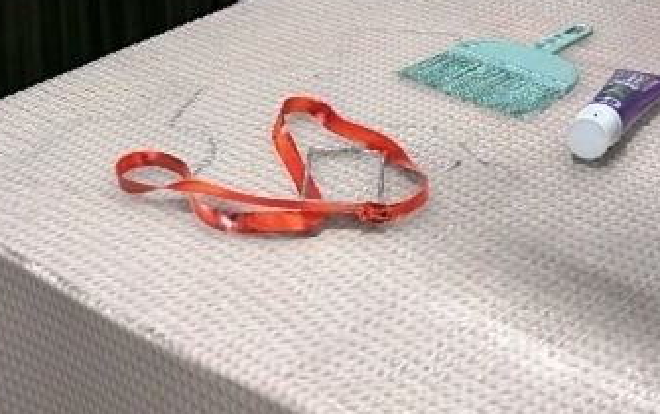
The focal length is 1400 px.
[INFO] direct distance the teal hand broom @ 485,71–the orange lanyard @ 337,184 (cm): 23.0
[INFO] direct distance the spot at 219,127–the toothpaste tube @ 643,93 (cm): 32.2
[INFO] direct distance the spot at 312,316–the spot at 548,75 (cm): 37.9
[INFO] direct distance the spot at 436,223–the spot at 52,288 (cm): 25.7
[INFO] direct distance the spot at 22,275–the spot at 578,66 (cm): 50.8
